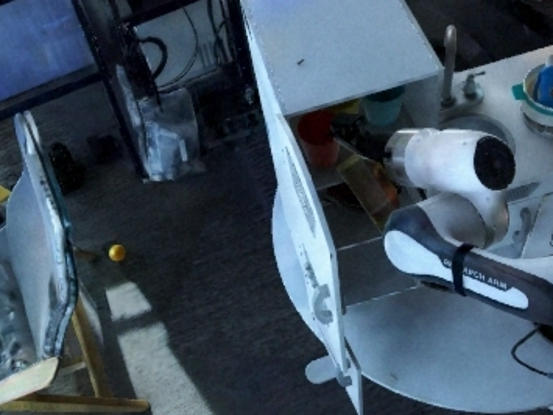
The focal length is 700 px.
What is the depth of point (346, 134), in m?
1.14
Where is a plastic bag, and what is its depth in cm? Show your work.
Pixel: (184, 131)
Opposite edges: (165, 95), (181, 176)
Size in the image = sqrt((181 - 165)**2 + (176 - 95)**2) = 83 px
Real size ~ 35.7 cm
Distance = focal length * real size / size in the image = 700 * 35.7 / 83 = 301.1 cm
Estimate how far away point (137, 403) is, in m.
2.40
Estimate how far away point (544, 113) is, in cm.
134.6
